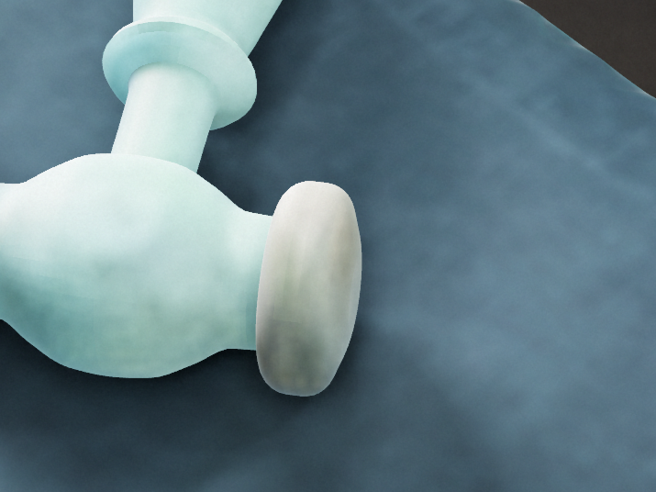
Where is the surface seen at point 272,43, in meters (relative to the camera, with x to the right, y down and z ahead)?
(-0.011, -0.038, 0.428)

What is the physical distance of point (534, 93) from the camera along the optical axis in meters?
0.417

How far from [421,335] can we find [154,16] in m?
0.074

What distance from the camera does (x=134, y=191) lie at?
1.188 feet

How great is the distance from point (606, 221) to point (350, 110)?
2.08 inches

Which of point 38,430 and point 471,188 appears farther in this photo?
point 471,188

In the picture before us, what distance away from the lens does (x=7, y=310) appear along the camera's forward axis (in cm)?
36.9

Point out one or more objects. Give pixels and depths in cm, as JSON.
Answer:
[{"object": "mint green toy hammer", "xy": [226, 278], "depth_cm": 36.2}]

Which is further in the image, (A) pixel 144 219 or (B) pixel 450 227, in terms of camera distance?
(B) pixel 450 227

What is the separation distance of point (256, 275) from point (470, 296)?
0.047 metres

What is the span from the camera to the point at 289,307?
0.354 metres

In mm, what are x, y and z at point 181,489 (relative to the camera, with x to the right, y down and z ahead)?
(-24, 40, 371)

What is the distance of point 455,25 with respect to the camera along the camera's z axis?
42.8cm

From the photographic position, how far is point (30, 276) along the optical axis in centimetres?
36.2

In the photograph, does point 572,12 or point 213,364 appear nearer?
point 213,364

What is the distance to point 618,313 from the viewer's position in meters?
0.387

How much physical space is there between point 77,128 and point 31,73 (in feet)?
0.055

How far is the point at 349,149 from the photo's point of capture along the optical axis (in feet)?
1.351
